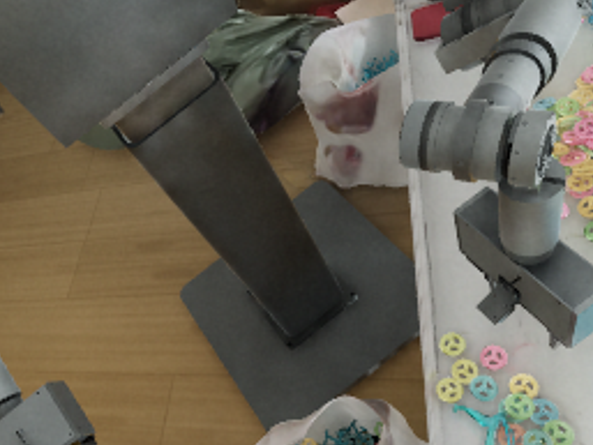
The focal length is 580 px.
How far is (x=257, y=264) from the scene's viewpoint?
1053 millimetres

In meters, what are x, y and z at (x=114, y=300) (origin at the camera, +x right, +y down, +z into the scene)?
(-0.514, 0.221, 1.558)

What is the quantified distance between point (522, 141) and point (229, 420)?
3.408 ft

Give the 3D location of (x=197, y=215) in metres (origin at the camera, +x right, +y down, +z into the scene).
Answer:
(-0.158, -0.009, 0.889)

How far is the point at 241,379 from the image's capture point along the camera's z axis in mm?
1296

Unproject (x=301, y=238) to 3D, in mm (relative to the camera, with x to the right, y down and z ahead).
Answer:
(2, 33, 1083)

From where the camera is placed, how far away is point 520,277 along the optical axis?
1.871 ft

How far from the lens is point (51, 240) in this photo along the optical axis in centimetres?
176.0

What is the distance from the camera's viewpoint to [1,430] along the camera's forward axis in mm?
689

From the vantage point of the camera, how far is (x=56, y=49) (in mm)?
609

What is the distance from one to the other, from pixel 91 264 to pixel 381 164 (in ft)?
2.902

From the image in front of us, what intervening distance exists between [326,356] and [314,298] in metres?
0.134

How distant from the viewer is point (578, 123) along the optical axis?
82.9 centimetres

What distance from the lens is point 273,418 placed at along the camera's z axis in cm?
122.7

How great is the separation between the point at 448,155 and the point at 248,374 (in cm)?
95.8

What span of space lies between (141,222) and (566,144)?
1.184 meters

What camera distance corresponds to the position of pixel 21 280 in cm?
171.0
